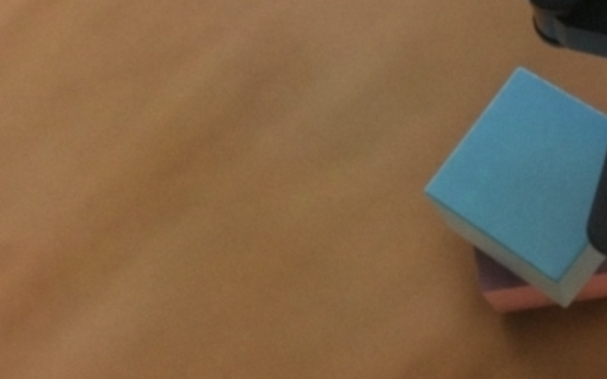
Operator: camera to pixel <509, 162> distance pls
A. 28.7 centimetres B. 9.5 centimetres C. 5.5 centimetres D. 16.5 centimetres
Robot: D.
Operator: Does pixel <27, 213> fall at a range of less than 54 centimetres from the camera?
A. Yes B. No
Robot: A.
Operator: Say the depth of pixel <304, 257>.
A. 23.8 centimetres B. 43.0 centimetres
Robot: A.
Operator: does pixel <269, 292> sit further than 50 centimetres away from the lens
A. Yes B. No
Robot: B.
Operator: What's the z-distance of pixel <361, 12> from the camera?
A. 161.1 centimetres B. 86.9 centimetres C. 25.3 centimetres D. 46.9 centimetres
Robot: C.
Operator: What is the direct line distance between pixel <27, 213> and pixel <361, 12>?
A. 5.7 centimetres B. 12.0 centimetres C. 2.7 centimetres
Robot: B.
